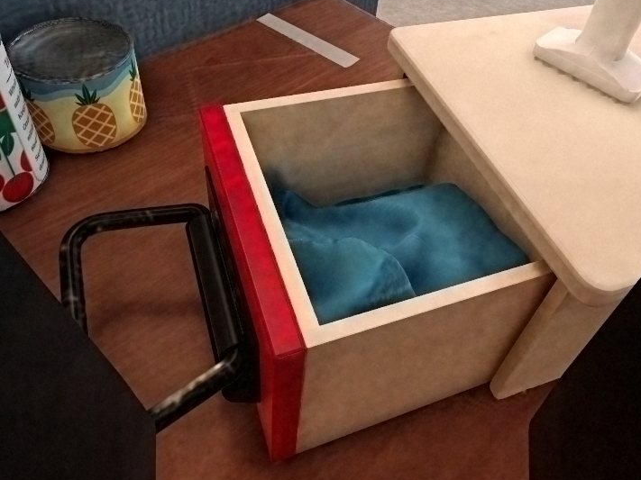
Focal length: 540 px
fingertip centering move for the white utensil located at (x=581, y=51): right: 99 mm; up: 99 mm
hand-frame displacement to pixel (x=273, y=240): left: 23 mm; up: 26 mm; forward: 86 mm
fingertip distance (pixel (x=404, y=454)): 143 mm
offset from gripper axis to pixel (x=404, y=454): right: 23 mm; down: 62 mm
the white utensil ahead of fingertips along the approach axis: 136 mm
